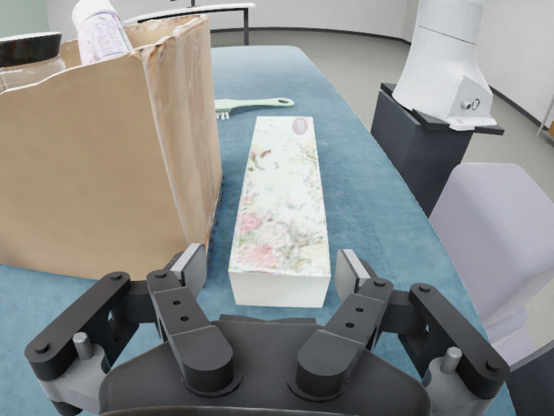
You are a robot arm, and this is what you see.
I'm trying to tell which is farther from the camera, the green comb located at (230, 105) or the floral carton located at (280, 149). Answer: The green comb.
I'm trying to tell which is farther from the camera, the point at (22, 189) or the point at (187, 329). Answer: The point at (22, 189).
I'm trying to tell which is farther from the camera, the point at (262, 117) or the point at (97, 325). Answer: The point at (262, 117).
